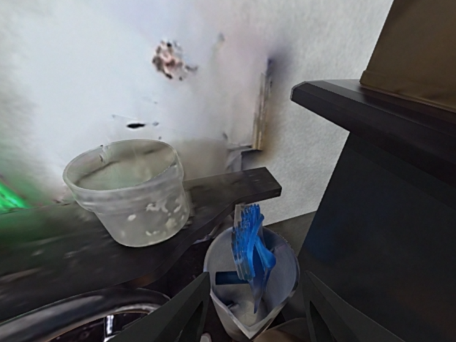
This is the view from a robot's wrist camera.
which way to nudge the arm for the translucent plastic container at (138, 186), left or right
Should be left.
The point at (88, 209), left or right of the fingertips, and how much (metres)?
For the point at (88, 209): 0.131 metres to the left.
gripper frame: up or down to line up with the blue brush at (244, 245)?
For pointing at the blue brush at (244, 245), the required vertical shift in the gripper's own frame is up.
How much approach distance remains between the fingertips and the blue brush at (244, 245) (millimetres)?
That'd be 13 millimetres.
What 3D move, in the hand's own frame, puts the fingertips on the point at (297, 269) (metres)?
The TCP reaches the point at (297, 269) after a tool-frame translation of 0.039 metres to the right, 0.044 metres down and 0.060 metres forward.
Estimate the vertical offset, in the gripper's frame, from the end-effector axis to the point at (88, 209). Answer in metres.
The up/down offset of the point at (88, 209) from the tool axis, in the gripper's own frame, is 0.024 metres up.
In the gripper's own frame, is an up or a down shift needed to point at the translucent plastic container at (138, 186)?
For pointing at the translucent plastic container at (138, 186), the required vertical shift in the tool frame is up.
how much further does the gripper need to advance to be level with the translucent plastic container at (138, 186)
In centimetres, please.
Around 4.7 centimetres to go.
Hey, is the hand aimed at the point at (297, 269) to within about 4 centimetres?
no
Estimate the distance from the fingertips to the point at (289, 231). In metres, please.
The gap is 0.425 metres.
